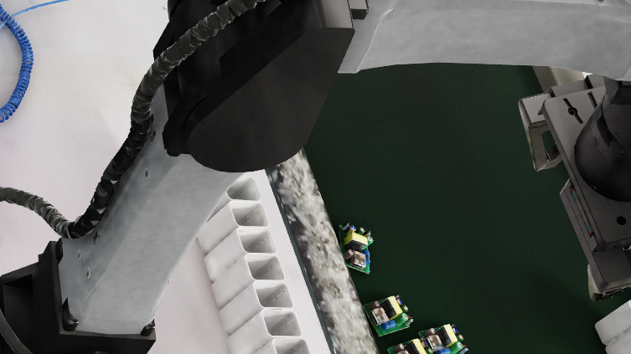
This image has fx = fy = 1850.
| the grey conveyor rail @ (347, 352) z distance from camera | 1.5 m |
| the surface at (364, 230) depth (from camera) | 1.7 m |
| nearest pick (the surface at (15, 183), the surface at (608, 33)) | the surface at (608, 33) |
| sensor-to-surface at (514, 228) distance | 1.8 m |
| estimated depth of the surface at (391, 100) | 1.8 m |
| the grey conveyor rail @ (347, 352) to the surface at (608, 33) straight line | 0.7 m |
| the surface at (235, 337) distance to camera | 1.5 m |
